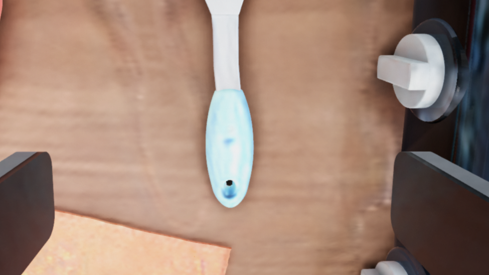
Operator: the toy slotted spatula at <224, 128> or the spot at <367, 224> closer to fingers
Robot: the toy slotted spatula
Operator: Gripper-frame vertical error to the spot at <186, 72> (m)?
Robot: 0.023 meters up
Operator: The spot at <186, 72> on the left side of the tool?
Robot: yes
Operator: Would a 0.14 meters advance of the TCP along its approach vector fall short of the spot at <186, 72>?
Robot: no
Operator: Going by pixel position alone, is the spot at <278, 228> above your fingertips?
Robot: no
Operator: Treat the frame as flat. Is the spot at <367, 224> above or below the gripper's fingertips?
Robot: below
